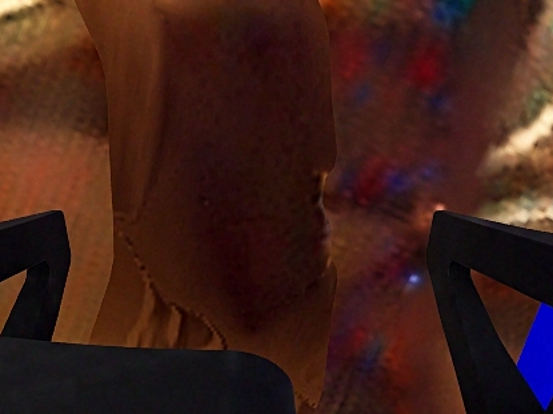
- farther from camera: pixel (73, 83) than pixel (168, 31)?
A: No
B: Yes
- B
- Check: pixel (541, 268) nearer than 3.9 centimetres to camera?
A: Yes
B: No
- B
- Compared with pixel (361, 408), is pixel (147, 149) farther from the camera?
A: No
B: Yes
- A
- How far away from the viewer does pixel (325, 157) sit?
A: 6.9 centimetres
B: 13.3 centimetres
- B
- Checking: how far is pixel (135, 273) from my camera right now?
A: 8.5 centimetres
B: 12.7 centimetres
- B
